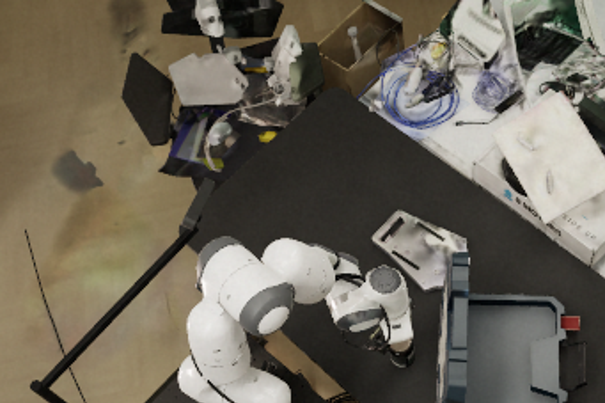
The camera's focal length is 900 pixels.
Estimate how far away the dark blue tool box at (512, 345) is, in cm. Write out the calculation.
Actual size ≈ 37.9 cm
Edges: (438, 344), (585, 347)
Size in the image = √((585 - 438)² + (347 - 344)²) = 147 px
Depth = focal length × actual size / size in the image = 900 × 37.9 / 147 = 232.0 cm
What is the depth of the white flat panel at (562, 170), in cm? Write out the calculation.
Actual size ≈ 30.4 cm
Edges: (526, 110), (583, 204)
Size in the image = √((583 - 526)² + (204 - 110)²) = 110 px
Depth = focal length × actual size / size in the image = 900 × 30.4 / 110 = 248.7 cm
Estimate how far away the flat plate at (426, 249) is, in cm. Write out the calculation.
Actual size ≈ 16.2 cm
Edges: (401, 268), (440, 227)
Size in the image = √((440 - 401)² + (268 - 227)²) = 57 px
Depth = focal length × actual size / size in the image = 900 × 16.2 / 57 = 255.8 cm
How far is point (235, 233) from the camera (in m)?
2.660
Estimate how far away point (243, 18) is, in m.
3.362
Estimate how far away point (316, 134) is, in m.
2.759
